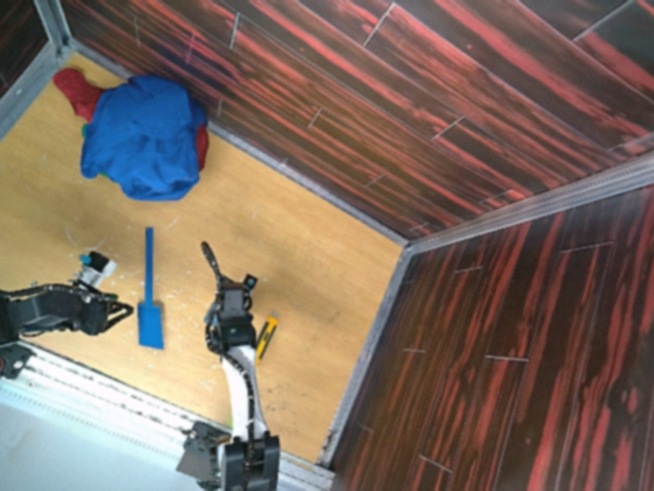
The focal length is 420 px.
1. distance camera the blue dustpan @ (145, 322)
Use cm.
108.3
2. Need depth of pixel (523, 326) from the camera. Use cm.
79.7
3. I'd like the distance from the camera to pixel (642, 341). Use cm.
57.6
